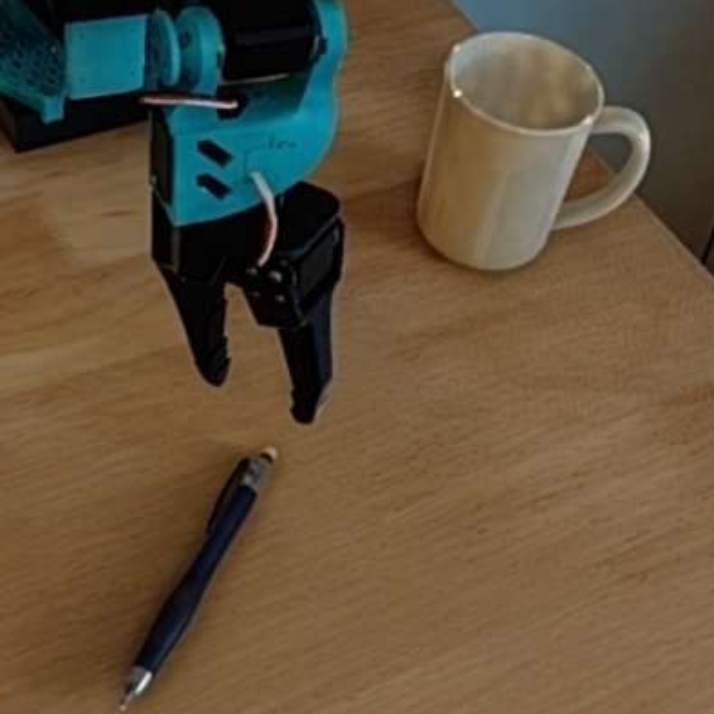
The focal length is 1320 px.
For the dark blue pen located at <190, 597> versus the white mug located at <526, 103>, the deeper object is the white mug.
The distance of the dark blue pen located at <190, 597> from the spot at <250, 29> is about 225 mm.
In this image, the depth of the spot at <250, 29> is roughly 440 mm.
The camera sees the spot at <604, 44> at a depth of 1245 mm.
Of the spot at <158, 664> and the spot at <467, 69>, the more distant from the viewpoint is the spot at <467, 69>.
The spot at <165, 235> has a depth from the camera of 507 mm.
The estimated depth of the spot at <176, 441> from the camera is 592 mm.
